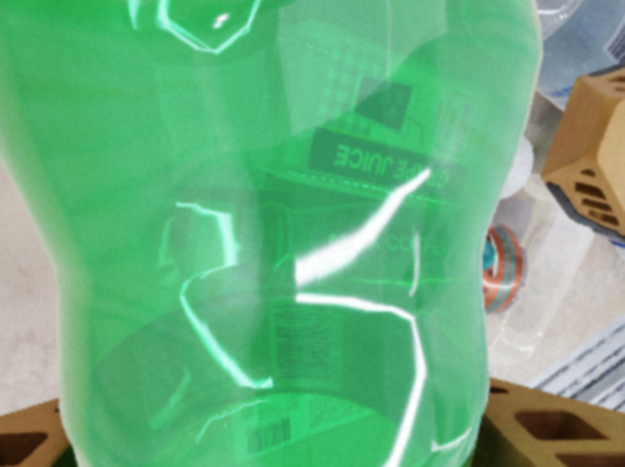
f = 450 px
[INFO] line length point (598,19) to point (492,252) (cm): 12
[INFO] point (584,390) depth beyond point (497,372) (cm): 11
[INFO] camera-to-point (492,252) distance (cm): 23
